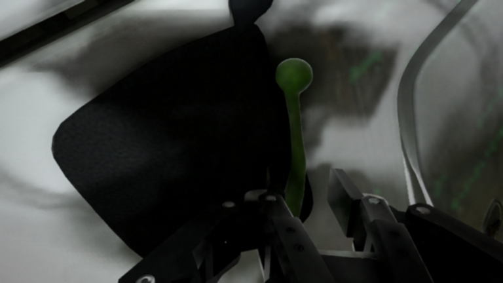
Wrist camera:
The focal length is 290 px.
fingertips to the point at column 495, row 42, full move in tool frame pls
(Unit: meters)
0.124 m to the right, 0.080 m up and 0.038 m forward.
From the tips of the fingers, how far is it to the point at column 499, row 14, in meters?
About 0.155 m.
For a straight-on approach to the point at column 458, row 54, what lateral and vertical repositioning does the gripper need first, in meters?
0.091 m to the right and 0.072 m up.
What's the depth of the point at column 458, row 54 in this frame, in meters?
About 0.171 m.
